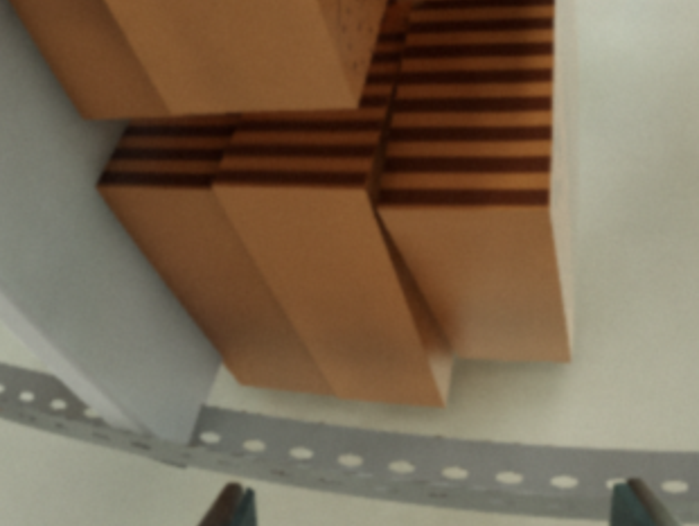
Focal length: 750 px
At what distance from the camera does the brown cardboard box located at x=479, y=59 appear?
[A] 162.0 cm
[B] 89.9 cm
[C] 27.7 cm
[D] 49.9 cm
[C] 27.7 cm

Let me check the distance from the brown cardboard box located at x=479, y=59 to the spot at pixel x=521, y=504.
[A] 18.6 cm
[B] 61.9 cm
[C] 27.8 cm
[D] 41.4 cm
[A] 18.6 cm

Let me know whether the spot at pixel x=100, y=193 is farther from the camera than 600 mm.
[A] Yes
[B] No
[B] No

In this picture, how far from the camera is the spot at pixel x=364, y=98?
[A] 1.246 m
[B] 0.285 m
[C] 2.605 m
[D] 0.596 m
[B] 0.285 m

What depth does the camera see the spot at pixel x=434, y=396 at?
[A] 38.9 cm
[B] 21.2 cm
[A] 38.9 cm

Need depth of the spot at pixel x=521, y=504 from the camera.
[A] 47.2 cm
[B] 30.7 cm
[B] 30.7 cm

